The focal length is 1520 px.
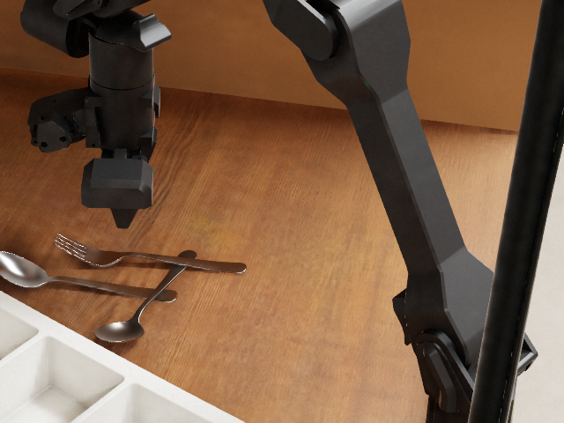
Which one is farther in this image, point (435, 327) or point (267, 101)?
point (267, 101)

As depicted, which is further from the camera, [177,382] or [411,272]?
[177,382]

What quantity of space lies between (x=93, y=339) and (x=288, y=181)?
332mm

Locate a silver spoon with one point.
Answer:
(30, 278)

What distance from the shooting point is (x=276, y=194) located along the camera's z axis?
162.4 centimetres

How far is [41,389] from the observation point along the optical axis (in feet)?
4.420

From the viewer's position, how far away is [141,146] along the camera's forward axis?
144.0 centimetres

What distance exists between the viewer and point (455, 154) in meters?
1.702

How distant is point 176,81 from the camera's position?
5.902ft

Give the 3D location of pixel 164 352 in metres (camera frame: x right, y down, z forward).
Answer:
(-0.109, 0.130, 1.401)

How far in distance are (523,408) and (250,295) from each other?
43.36 inches

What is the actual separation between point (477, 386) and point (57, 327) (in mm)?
540

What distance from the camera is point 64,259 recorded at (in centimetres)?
151.5

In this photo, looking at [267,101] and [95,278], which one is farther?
[267,101]

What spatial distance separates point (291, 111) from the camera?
176.9cm

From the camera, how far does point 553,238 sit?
286.6cm

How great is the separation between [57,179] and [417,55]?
1.400ft

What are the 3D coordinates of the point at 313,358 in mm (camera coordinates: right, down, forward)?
(29, 135, 1400)
